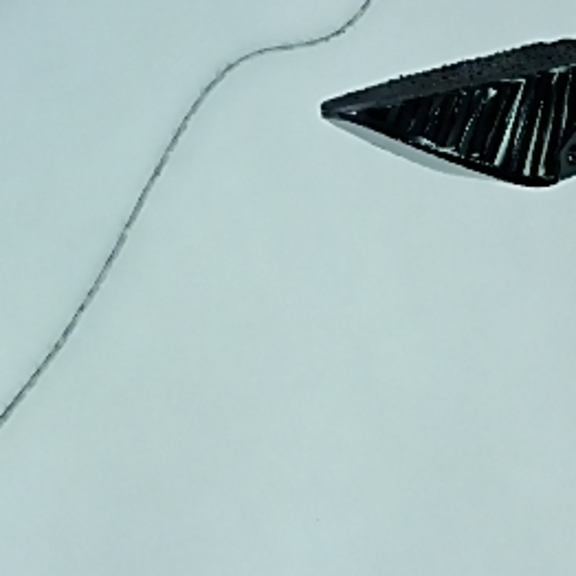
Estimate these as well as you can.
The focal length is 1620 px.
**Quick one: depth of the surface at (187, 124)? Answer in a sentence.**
I'd estimate 507 millimetres.

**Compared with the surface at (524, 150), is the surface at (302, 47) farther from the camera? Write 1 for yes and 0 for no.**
1

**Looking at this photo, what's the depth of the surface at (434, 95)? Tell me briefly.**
340 millimetres or so.

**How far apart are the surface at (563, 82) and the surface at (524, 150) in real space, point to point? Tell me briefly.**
Estimated: 17 millimetres.

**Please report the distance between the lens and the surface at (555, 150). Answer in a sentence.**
I'd estimate 356 millimetres.

